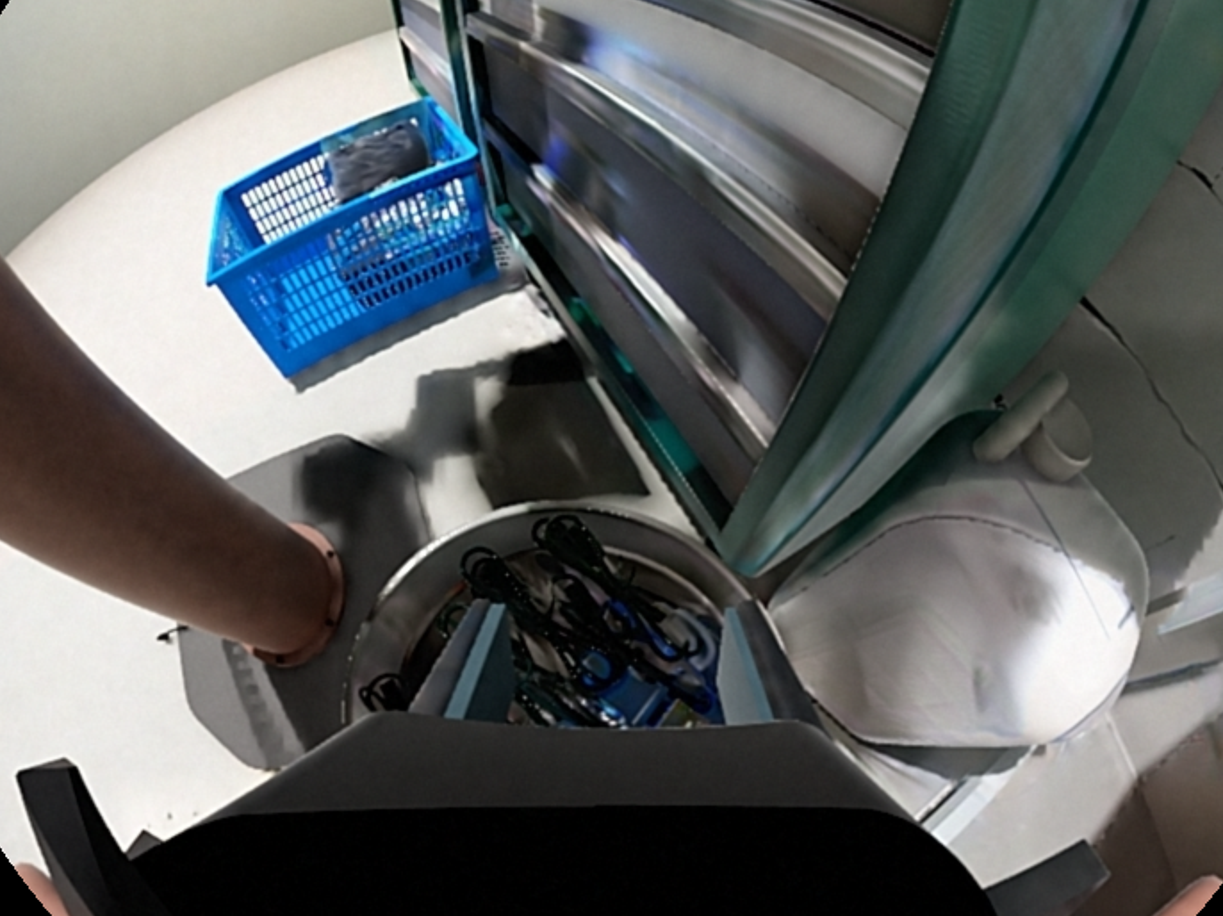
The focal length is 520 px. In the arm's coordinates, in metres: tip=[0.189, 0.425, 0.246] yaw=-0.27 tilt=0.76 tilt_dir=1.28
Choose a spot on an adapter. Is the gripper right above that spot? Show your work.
Adapter: pixel (708, 649)
Where the gripper would land: (616, 684)
Offset right in the image ≈ 0.056 m
Offset up in the image ≈ 0.021 m
Image right, in the arm's axes = (cos(yaw), sin(yaw)) = (cos(-0.27), sin(-0.27)) = (0.964, -0.267)
Image up, in the arm's axes = (-sin(yaw), cos(yaw)) = (0.267, 0.964)
Move = offset right × image right + offset up × image up = 0.056 × (0.964, -0.267) + 0.021 × (0.267, 0.964) = (0.060, 0.005) m
New position = tip + move = (0.189, 0.425) + (0.060, 0.005) = (0.249, 0.430) m
Length of the move = √(0.060² + 0.005²) = 0.060 m
Lined up (within 0.02 m)? 0.060 ≥ 0.02, so no
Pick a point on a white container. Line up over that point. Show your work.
White container: pixel (1038, 590)
Where the gripper would land: (616, 684)
Offset right in the image ≈ 0.254 m
Offset up in the image ≈ 0.020 m
Image right, in the arm's axes = (cos(yaw), sin(yaw)) = (cos(-0.27), sin(-0.27)) = (0.964, -0.267)
Image up, in the arm's axes = (-sin(yaw), cos(yaw)) = (0.267, 0.964)
Move = offset right × image right + offset up × image up = 0.254 × (0.964, -0.267) + 0.020 × (0.267, 0.964) = (0.250, -0.049) m
New position = tip + move = (0.189, 0.425) + (0.250, -0.049) = (0.439, 0.376) m
Length of the move = √(0.250² + (-0.049)²) = 0.255 m
Lined up already (within 0.02 m)? 0.255 ≥ 0.02, so no
